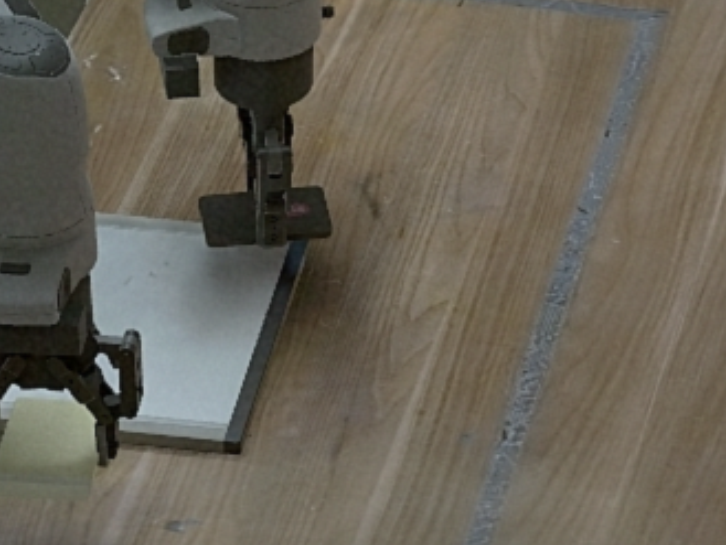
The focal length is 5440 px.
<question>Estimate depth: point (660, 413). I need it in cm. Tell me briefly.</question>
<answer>The depth of point (660, 413) is 403 centimeters.</answer>
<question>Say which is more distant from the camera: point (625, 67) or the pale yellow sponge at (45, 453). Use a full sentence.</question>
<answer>Looking at point (625, 67) and the pale yellow sponge at (45, 453), the one further back is point (625, 67).</answer>
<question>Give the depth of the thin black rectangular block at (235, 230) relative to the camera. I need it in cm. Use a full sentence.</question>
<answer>From where the picture was taken, the thin black rectangular block at (235, 230) is about 414 centimeters away.</answer>
